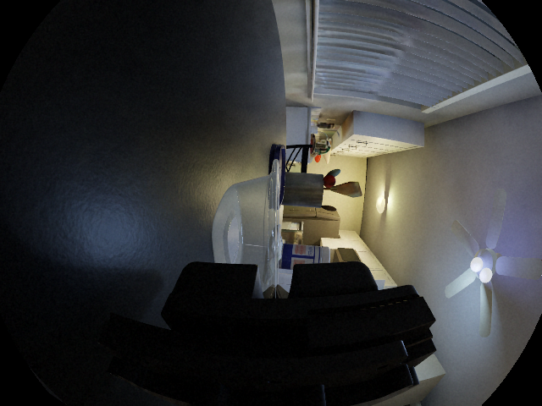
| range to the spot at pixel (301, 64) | 110.2cm |
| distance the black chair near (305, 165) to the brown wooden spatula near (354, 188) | 88.7cm |
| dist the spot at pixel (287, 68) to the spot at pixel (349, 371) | 149.6cm |
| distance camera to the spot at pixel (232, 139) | 22.9cm |
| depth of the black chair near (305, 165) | 152.1cm |
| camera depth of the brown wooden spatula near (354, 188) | 66.7cm |
